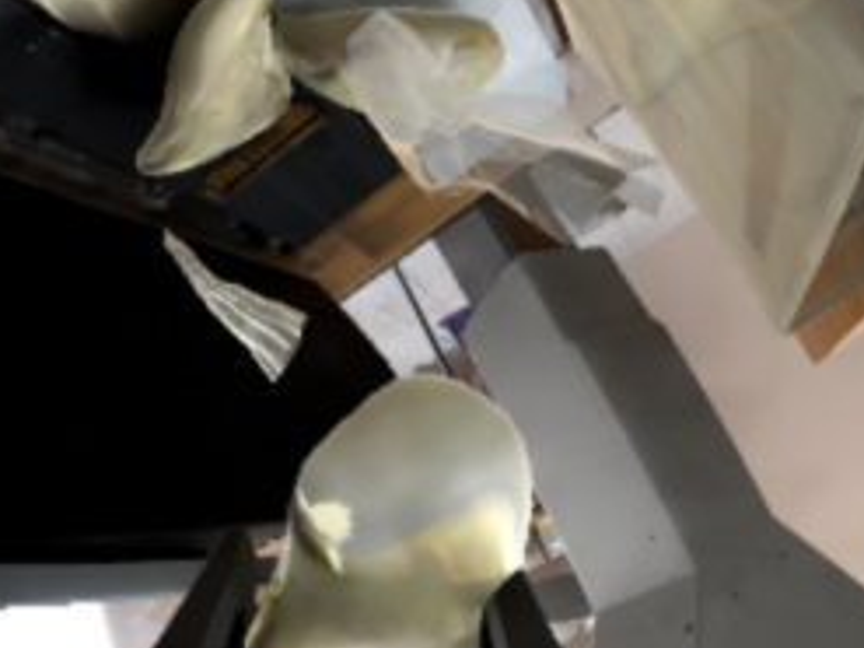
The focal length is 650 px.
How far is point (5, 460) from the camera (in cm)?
16.2
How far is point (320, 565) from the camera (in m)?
0.096
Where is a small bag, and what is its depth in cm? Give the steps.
Location: (407, 583)
Edges: (290, 502), (509, 575)
Span in the image = √((509 − 290)² + (575 − 502)²) = 231 px
True span ≈ 3.5 cm
Distance = focal length × true span / span in the image = 650 × 3.5 / 231 = 9.8 cm
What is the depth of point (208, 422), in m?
0.252
